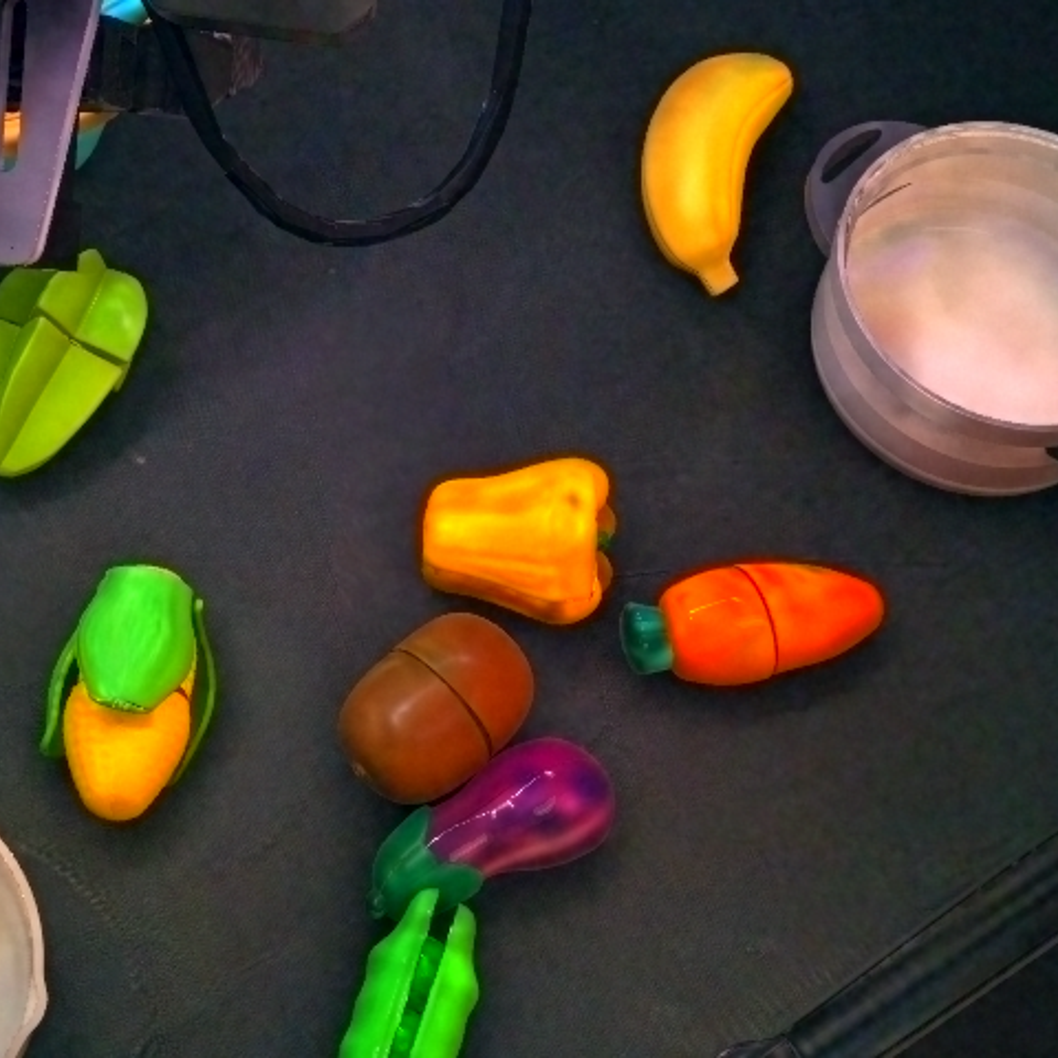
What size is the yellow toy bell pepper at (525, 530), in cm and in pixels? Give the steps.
True size ≈ 5.5 cm
Endpoints: (423, 530), (599, 530)
Size in pixels = 599 - 423 = 176 px
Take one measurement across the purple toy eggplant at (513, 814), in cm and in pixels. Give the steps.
True size ≈ 7.6 cm
Endpoints: (372, 872), (608, 777)
Size in pixels = sqrt((608 - 372)^2 + (872 - 777)^2) = 254 px
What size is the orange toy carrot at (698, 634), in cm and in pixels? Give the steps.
True size ≈ 4.5 cm
Endpoints: (626, 652), (768, 617)
Size in pixels = sqrt((768 - 626)^2 + (652 - 617)^2) = 146 px
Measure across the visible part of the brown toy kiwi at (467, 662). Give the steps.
True size ≈ 4.1 cm
Endpoints: (429, 621), (522, 720)
Size in pixels = sqrt((522 - 429)^2 + (720 - 621)^2) = 136 px
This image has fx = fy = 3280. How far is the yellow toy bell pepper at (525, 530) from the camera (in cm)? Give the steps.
Distance from the camera = focal length * true size / size in pixels = 3280 * 5.5 / 176 = 102.5 cm
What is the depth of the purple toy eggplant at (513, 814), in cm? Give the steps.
Distance from the camera = focal length * true size / size in pixels = 3280 * 7.6 / 254 = 98.1 cm
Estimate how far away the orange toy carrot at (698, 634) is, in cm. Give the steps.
Distance from the camera = focal length * true size / size in pixels = 3280 * 4.5 / 146 = 101.1 cm
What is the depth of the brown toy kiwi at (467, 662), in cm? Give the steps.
Distance from the camera = focal length * true size / size in pixels = 3280 * 4.1 / 136 = 98.9 cm
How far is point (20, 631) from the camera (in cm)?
101.2
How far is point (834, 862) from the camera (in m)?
1.014
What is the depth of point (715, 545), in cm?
106.0
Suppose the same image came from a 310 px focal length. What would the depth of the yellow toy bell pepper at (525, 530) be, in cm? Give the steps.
Distance from the camera = focal length * true size / size in pixels = 310 * 5.5 / 176 = 9.7 cm
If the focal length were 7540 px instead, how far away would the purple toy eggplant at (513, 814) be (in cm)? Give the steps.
Distance from the camera = focal length * true size / size in pixels = 7540 * 7.6 / 254 = 225.6 cm
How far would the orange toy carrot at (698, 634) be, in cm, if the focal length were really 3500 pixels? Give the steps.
Distance from the camera = focal length * true size / size in pixels = 3500 * 4.5 / 146 = 107.9 cm
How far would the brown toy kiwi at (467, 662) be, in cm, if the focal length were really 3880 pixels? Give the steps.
Distance from the camera = focal length * true size / size in pixels = 3880 * 4.1 / 136 = 117.0 cm
